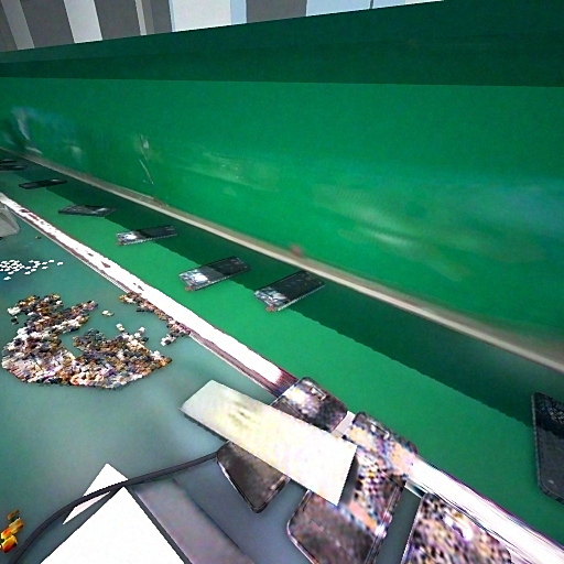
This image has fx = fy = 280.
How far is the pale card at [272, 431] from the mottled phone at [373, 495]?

Roughly 5.2 inches.

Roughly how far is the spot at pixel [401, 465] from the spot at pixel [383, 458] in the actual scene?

Estimated: 0.8 inches.

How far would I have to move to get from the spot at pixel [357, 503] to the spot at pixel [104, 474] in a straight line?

~11.2 inches

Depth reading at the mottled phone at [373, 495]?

Its depth is about 12.3 inches.

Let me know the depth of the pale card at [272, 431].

Close to 14.2 inches.

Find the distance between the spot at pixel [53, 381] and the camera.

Around 16.3 inches.

